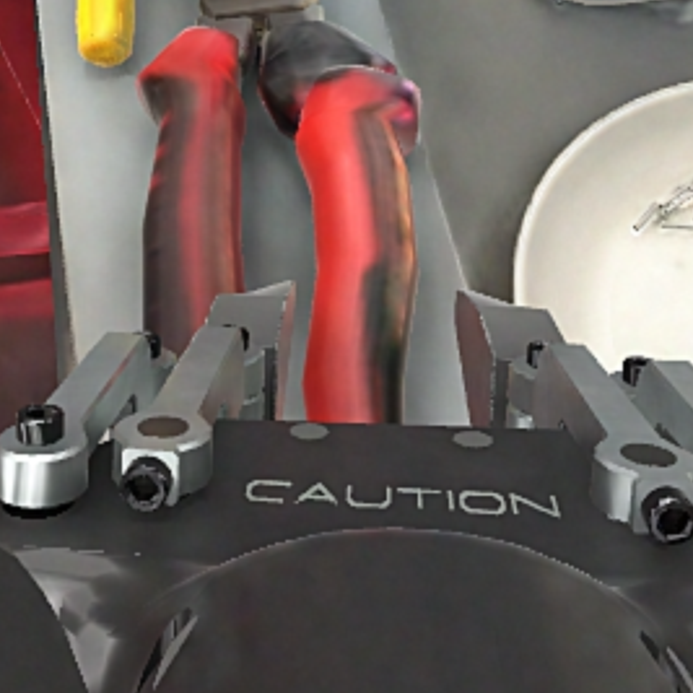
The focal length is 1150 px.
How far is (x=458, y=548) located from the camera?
0.095 meters

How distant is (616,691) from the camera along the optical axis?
0.279ft

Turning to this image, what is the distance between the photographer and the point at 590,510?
0.423 ft

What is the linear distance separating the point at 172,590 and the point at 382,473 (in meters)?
0.035

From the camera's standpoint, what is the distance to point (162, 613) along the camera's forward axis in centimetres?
10.5

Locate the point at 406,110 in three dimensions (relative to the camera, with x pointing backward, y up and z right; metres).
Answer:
(-0.267, 0.055, 0.014)

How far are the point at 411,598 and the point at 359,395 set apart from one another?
145 mm

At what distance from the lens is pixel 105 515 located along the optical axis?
124mm

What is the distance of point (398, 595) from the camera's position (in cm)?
8.8

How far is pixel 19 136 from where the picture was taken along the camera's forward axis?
1.041 m

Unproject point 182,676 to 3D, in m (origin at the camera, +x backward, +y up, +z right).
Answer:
(-0.090, -0.024, -0.012)

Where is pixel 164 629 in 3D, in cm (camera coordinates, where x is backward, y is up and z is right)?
(-10.2, -2.4, -1.6)

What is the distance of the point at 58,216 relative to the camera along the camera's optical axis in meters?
0.294

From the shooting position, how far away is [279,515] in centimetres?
12.5
